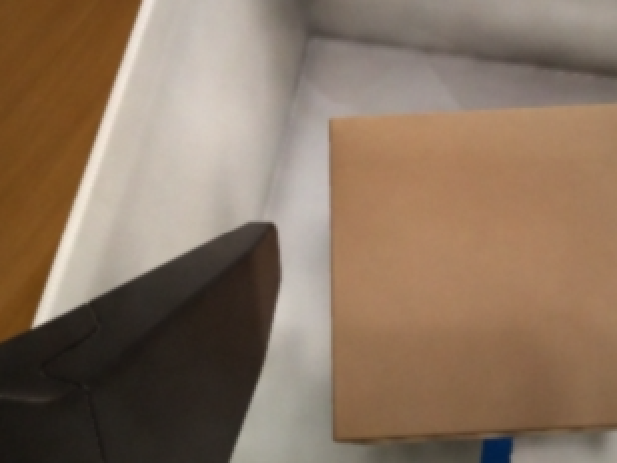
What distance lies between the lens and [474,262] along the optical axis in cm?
12.8

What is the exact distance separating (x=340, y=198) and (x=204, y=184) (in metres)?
0.034

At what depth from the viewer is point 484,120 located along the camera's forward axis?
0.135 meters

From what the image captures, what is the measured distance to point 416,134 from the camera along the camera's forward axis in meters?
0.136

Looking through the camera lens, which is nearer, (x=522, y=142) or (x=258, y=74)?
(x=522, y=142)

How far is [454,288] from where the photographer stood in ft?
0.417

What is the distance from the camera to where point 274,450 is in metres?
0.180

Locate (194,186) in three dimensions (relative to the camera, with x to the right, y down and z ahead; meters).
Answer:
(-0.022, -0.009, 0.151)

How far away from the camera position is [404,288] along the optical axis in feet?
0.422

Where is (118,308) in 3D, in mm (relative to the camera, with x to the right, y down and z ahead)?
(-19, 8, 81)

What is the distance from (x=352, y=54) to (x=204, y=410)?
0.460 feet

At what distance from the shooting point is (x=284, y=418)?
0.182 m

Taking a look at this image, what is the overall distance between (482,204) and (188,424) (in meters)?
0.069

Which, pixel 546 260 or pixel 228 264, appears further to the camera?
pixel 546 260

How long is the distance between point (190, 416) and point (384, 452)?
101 mm

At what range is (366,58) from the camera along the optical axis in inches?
8.12
